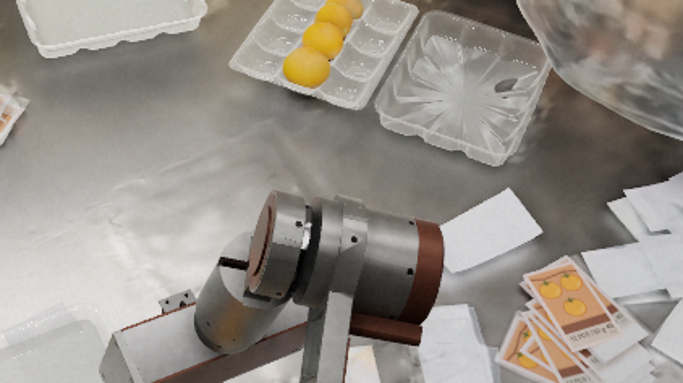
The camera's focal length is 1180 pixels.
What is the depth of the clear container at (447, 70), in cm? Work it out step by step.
Physical size ≈ 16.7 cm
Edge pixels: (396, 62), (534, 110)
Size in pixels = √((534 - 396)² + (110 - 62)²) = 146 px
Distance from the camera = focal length · physical size / size in pixels = 1180 · 16.7 / 146 = 135.0 cm
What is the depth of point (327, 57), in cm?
137.0
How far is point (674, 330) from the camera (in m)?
1.16
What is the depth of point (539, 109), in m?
1.38
